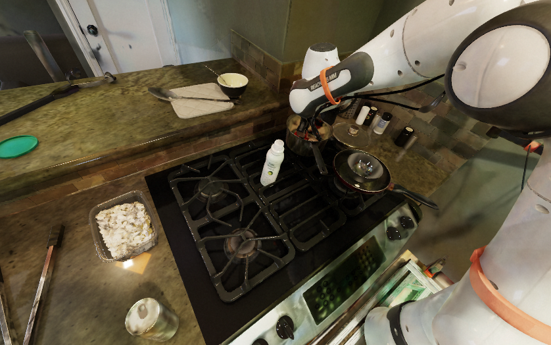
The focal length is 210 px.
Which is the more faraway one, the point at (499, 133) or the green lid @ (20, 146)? The point at (499, 133).
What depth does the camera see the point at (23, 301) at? About 46.0cm.
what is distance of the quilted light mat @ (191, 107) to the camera About 72.6cm.
